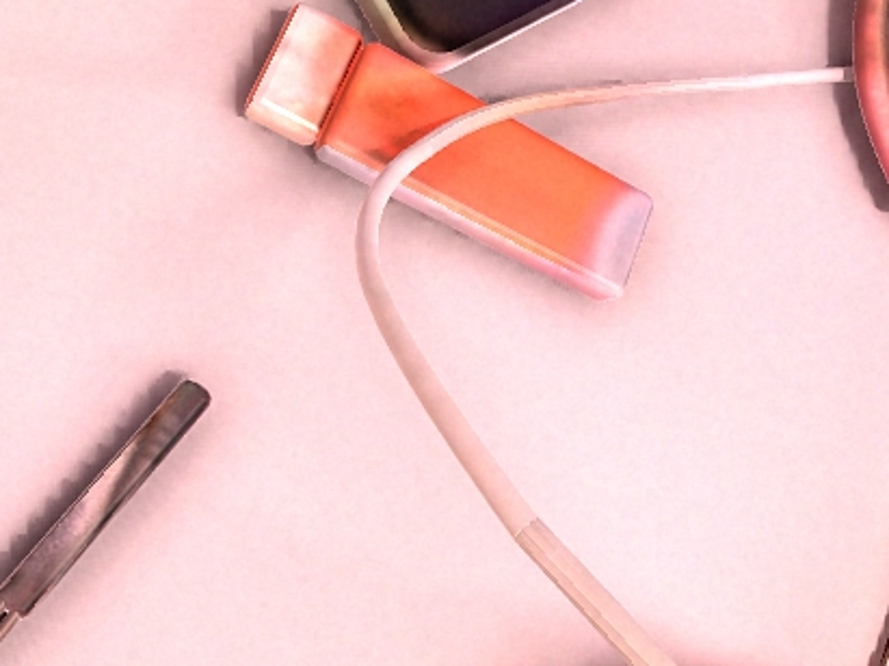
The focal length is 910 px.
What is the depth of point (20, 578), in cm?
14.4
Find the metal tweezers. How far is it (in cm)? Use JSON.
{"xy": [133, 472], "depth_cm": 15.2}
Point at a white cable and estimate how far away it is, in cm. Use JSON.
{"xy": [392, 325], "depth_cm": 12.1}
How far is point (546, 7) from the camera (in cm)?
19.3
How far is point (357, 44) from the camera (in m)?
0.18
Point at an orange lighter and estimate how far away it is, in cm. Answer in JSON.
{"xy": [496, 176], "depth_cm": 18.2}
